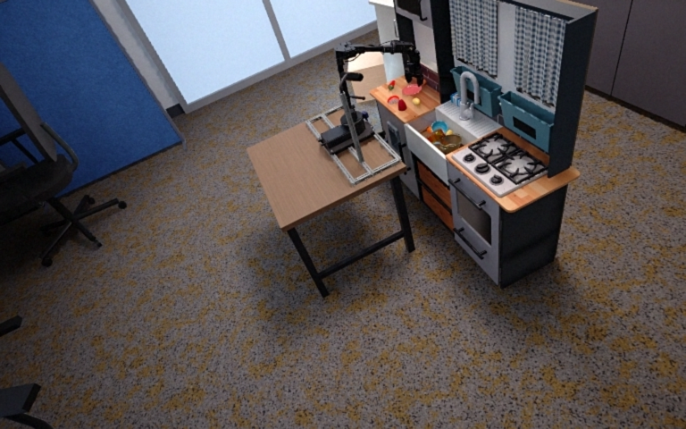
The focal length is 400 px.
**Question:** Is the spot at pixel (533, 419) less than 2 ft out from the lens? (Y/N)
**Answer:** N

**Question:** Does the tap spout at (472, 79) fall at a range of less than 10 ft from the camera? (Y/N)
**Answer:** Y

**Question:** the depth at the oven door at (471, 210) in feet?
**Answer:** I'd say 5.3 ft.

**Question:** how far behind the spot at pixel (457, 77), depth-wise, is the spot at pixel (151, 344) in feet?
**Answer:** by 1.1 ft

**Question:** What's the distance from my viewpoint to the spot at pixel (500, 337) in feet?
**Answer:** Roughly 5.1 ft from the viewpoint.

